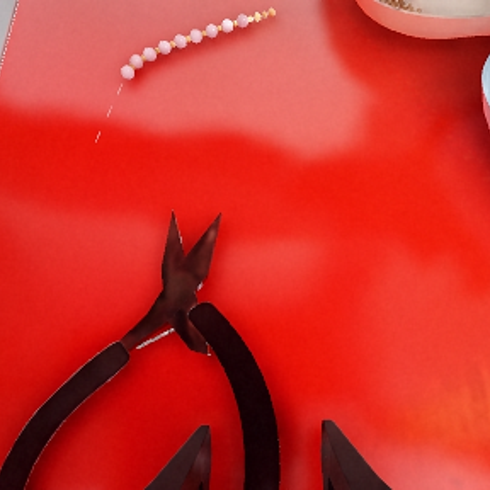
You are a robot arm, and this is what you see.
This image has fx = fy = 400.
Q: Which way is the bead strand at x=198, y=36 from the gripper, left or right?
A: My answer: left.
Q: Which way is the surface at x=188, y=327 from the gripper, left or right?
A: My answer: left.
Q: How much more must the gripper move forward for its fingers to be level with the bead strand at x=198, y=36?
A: Still 13 cm.
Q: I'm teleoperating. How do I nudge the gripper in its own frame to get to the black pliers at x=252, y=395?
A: Estimate: 0 cm left, 1 cm up and 1 cm forward.
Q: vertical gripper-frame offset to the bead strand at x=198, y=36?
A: Jog 13 cm up.
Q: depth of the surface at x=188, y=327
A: Roughly 14 cm from the viewpoint.
